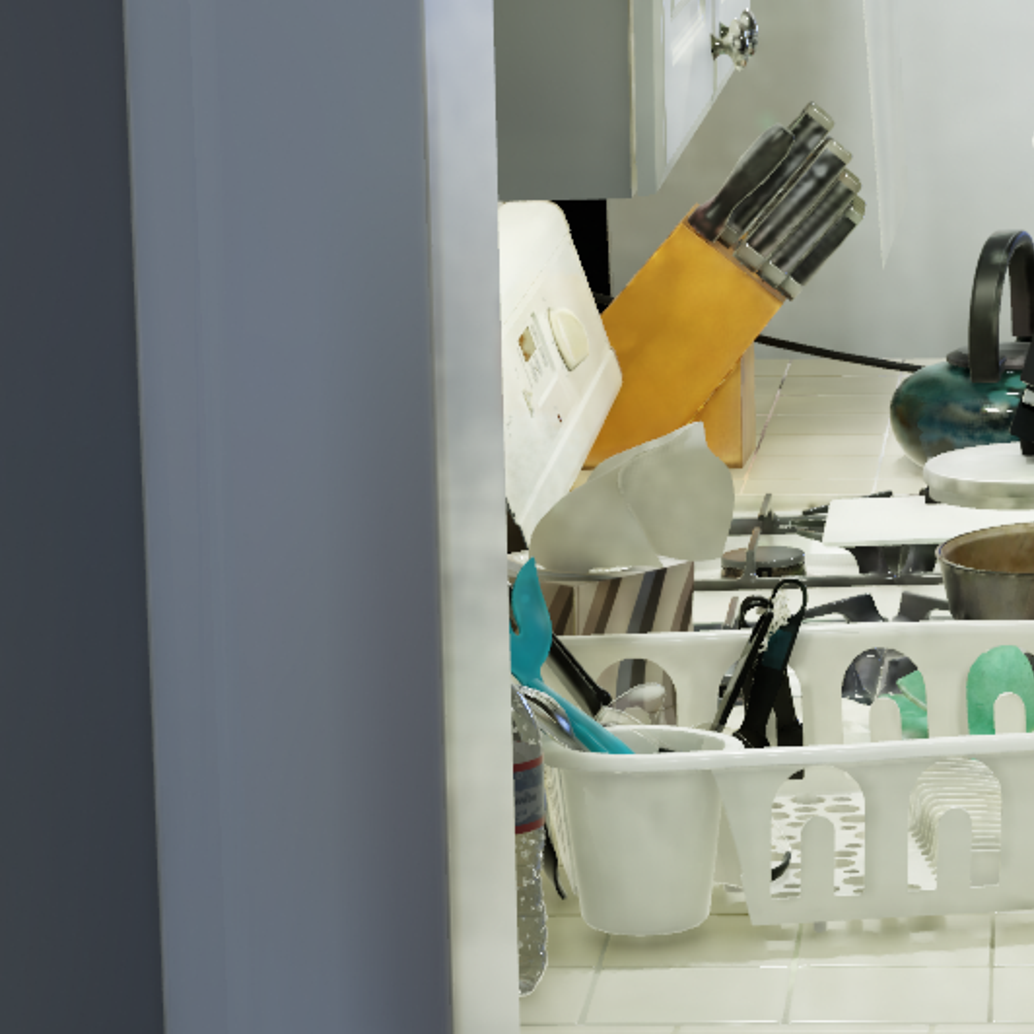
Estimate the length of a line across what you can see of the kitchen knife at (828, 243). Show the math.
Physical span ≈ 9.9 cm
Edges: (784, 295), (858, 209)
Span in the image = sqrt((858 - 784)^2 + (295 - 209)^2) = 113 px
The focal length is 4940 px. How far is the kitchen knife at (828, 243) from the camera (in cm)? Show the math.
Distance = focal length * physical span / span in the image = 4940 * 9.9 / 113 = 432.8 cm
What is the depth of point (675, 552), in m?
3.21
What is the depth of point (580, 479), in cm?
422.9
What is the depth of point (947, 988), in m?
2.74
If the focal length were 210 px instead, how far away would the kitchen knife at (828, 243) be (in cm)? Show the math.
Distance = focal length * physical span / span in the image = 210 * 9.9 / 113 = 18.4 cm
